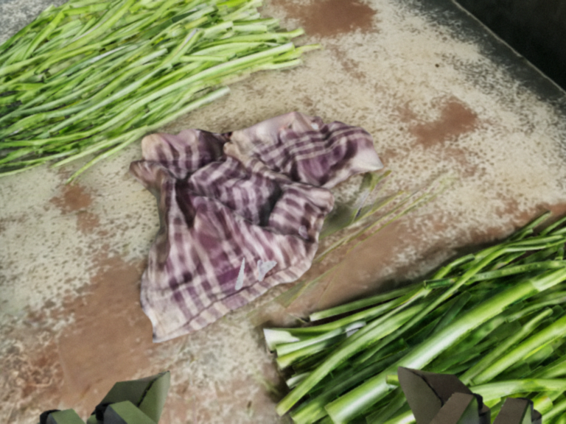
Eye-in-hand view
Looking at this photo, would you say the point at <328, 274> is nearer to the camera than the point at <133, 22>? Yes or no?
Yes
Which object lies further away from the lens, the point at <340, 29> or the point at <287, 261>? Use a full sentence.
Looking at the point at <340, 29> and the point at <287, 261>, the one further back is the point at <340, 29>.
What is the direct line distance between the purple plaid cloth at <246, 219> and the point at <133, 22>? Use a full sentence.
The 3D distance between the purple plaid cloth at <246, 219> and the point at <133, 22> comes to 0.283 m.
The purple plaid cloth at <246, 219> — depth? Use a full sentence.
From the viewpoint of this photo, the purple plaid cloth at <246, 219> is 0.467 m away.
From where this photo was taken, how far away is the point at <99, 243>? Use a full sentence.
In camera coordinates, the point at <99, 243> has a depth of 0.479 m.
distance camera the point at <280, 364>
Use a full sentence.
In this image, the depth of the point at <280, 364> is roughly 0.392 m.
Find the real distance, not the image one, between the point at <340, 29> and the point at <99, 243>. Use a full sentence.
The segment joining the point at <340, 29> and the point at <99, 243> has a length of 0.351 m.
